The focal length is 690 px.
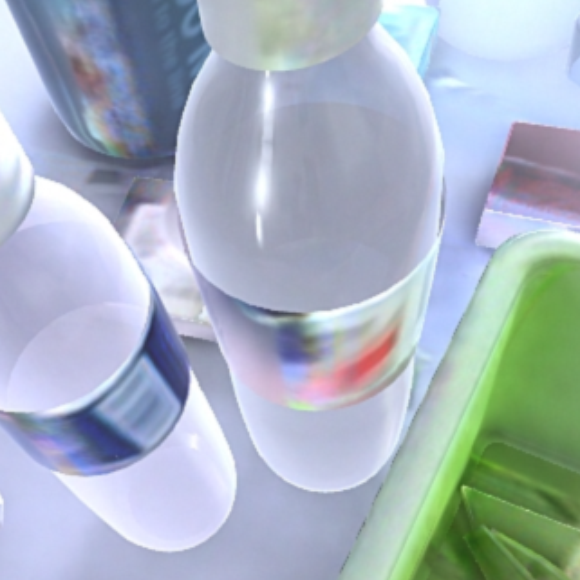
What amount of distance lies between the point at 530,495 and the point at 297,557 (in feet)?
0.313

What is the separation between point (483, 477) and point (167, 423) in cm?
15.6

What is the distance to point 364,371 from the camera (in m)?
0.192

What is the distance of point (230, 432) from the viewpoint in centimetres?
31.1

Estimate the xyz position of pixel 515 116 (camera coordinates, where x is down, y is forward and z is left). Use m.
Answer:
(-0.087, 0.398, -0.114)

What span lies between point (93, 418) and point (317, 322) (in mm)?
59

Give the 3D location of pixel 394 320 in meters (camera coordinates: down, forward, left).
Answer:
(0.008, 0.177, -0.025)

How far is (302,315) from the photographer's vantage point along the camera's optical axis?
0.528ft

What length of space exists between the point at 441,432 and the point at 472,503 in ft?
0.363

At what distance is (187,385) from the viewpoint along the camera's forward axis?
0.197m

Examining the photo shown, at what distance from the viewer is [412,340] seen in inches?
7.95

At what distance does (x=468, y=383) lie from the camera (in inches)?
7.57

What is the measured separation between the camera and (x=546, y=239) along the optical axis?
215mm

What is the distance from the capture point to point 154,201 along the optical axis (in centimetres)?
36.6

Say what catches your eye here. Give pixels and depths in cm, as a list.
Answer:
- water bottle (53, 259): 13.7 cm
